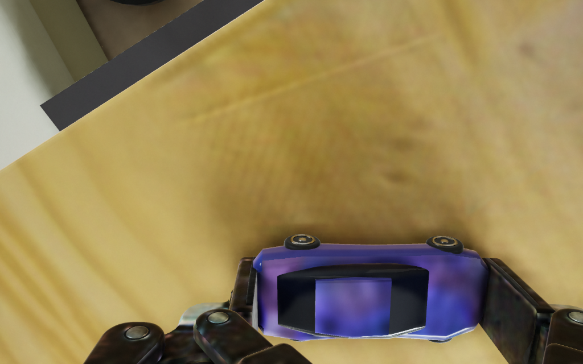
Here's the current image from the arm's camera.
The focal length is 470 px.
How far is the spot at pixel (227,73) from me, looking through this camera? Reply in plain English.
By my estimate, the spot at pixel (227,73) is 14.8 cm from the camera.
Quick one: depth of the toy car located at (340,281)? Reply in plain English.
The range from the camera to the toy car located at (340,281) is 14.0 cm.
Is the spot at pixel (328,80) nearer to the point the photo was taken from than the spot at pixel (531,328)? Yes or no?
no
